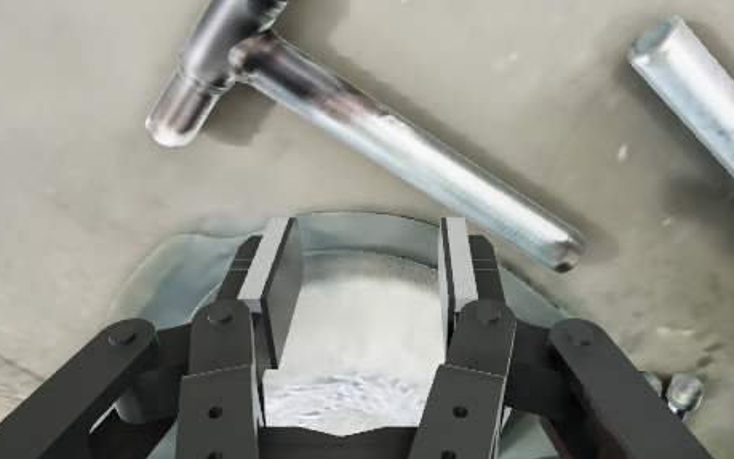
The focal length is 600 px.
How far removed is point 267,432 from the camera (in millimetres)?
108

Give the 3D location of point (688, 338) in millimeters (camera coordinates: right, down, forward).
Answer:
(197, 67, 357)

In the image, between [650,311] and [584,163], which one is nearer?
[584,163]

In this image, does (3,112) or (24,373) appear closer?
(3,112)

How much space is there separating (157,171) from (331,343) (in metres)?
0.13

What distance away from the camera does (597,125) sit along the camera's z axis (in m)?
0.29

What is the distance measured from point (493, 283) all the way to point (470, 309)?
1.7cm

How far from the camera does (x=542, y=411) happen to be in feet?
0.42

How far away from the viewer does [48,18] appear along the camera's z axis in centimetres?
28.6

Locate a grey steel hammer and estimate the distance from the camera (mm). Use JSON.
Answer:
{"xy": [240, 37], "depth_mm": 256}

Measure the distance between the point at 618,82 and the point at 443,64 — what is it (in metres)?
0.08

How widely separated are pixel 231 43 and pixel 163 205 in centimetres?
11.4

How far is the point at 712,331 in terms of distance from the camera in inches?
13.92

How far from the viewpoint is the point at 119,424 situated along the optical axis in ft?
0.44

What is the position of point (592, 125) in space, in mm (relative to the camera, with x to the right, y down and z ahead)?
(113, -52, 290)

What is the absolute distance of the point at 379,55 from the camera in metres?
0.28

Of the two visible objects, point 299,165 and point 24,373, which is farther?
point 24,373

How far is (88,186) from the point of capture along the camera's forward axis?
1.091ft

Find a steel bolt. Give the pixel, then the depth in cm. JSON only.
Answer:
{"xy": [690, 395], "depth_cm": 35.6}
